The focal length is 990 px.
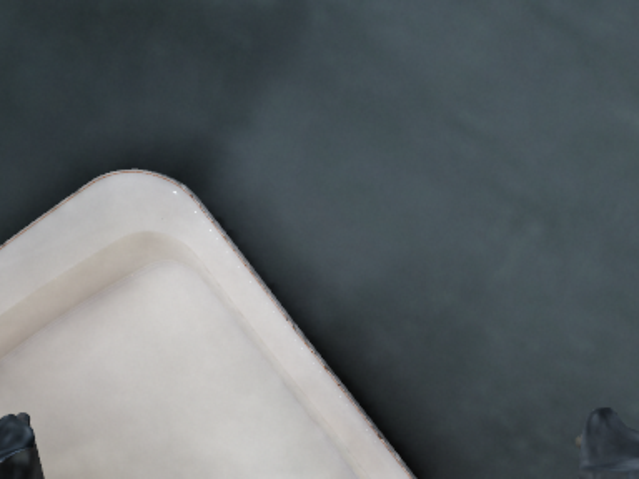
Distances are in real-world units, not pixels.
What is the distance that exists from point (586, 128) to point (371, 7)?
0.150 feet

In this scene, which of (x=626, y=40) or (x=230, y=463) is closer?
(x=626, y=40)

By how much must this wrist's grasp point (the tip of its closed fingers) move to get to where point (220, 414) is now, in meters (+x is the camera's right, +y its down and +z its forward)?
(-0.018, 0.012, 0.082)

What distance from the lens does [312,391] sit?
187mm

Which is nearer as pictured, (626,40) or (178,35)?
(626,40)

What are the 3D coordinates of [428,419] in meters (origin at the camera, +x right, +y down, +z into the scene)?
(0.021, 0.035, 0.194)

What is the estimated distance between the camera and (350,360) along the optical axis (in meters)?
0.20

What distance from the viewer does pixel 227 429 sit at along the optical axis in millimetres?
204

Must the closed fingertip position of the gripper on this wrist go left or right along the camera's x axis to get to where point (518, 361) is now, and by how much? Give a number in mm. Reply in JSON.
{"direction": "right", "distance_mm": 39}

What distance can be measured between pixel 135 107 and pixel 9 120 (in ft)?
0.10

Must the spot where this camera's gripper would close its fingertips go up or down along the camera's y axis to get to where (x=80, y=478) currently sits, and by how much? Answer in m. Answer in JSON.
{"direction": "down", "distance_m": 0.028}

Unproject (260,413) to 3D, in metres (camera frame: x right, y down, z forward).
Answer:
(-0.012, 0.035, 0.201)

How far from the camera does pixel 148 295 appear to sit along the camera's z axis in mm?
206

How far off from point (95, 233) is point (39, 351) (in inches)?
1.39

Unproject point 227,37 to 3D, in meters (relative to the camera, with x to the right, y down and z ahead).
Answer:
(-0.018, -0.040, 0.197)

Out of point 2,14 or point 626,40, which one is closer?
point 626,40

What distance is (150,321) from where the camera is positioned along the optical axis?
206 mm

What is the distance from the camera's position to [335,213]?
19.4 cm

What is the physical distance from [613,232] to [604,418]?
7.1 cm

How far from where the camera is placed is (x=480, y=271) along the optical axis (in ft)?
0.61

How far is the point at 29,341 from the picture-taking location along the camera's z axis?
0.22 meters

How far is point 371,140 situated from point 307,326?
0.04 m

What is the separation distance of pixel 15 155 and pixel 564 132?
0.378 feet

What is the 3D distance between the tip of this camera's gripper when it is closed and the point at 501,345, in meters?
0.08

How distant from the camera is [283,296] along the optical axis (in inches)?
7.86
